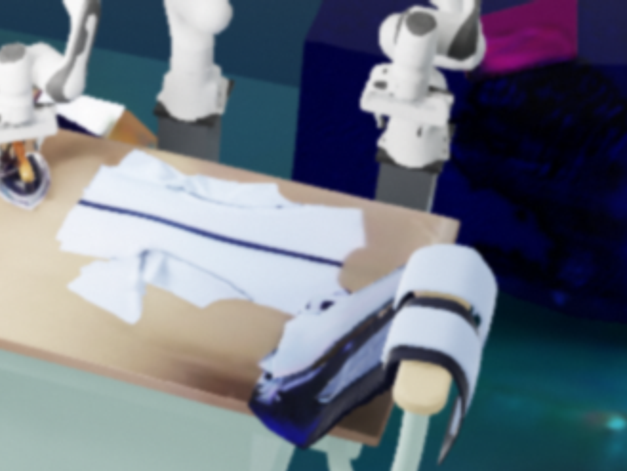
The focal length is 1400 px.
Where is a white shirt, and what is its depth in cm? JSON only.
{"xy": [258, 245], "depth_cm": 340.6}
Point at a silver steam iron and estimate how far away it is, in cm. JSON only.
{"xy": [20, 178], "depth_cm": 349.8}
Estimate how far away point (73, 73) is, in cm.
330.3
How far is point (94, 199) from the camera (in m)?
3.524
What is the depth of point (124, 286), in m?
3.296
